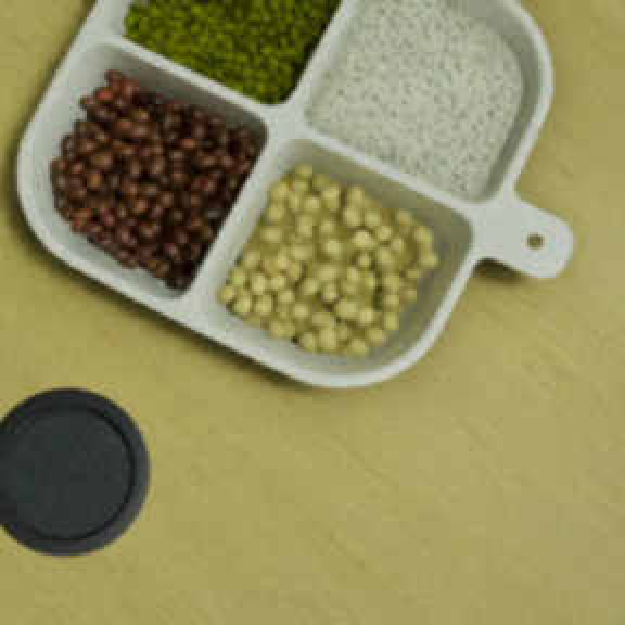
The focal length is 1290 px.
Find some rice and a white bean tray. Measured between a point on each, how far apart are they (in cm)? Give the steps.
Rice: at (404, 27), depth ≈ 47.6 cm
White bean tray: at (485, 235), depth ≈ 44.9 cm
Gap in the image plane ≈ 8.2 cm
Depth gap = 47.6 − 44.9 = 2.7 cm
Total distance = √(gap in the image plane² + depth gap²) = √(8.2² + 2.7²) = 8.6 cm
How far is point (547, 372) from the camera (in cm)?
46.3
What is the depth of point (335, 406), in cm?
46.2
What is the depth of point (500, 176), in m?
0.456
